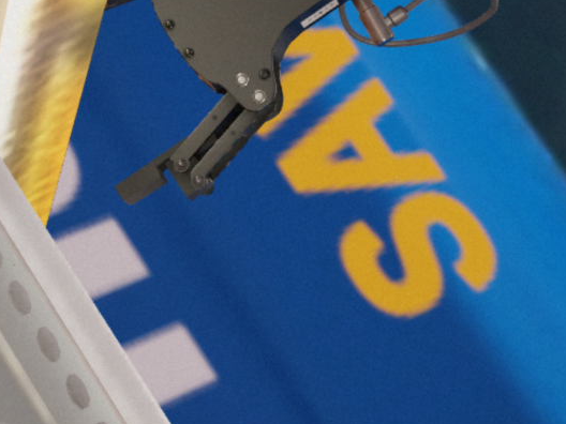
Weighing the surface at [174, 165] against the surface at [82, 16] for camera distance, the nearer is the surface at [82, 16].
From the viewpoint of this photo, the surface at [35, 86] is 899mm away.
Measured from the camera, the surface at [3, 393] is 847mm away.
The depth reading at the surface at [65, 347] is 832mm.
